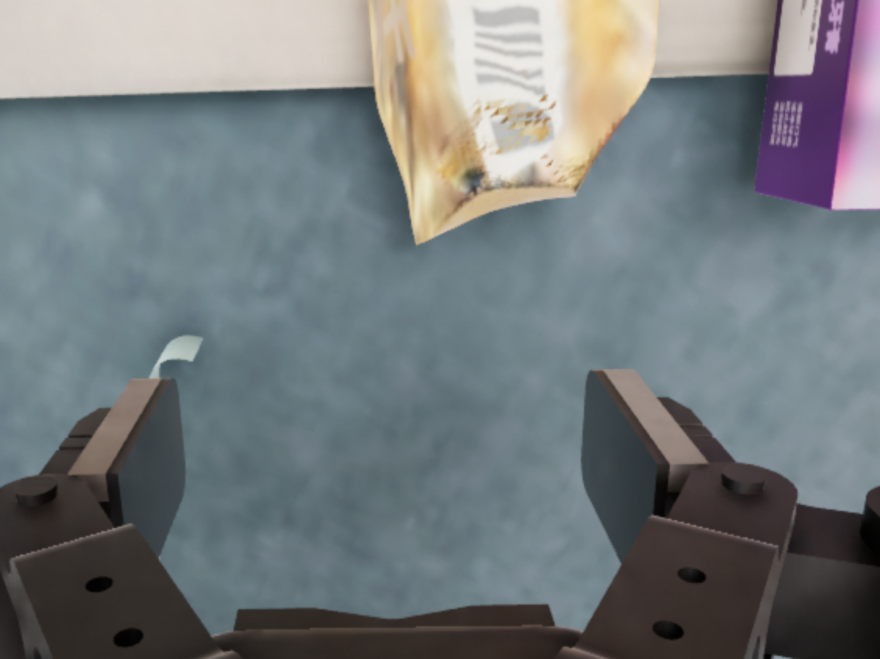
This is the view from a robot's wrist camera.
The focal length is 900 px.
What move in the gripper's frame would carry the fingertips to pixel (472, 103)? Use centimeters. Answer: right: 2.0 cm, up: 4.9 cm, forward: 5.4 cm
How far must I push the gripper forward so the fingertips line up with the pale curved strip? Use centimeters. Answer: about 8.8 cm
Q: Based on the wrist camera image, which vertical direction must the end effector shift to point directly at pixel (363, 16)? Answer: up
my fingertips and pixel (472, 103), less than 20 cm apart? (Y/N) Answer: Y
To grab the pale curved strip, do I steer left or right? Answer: left
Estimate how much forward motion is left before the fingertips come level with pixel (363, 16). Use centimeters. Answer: about 8.7 cm
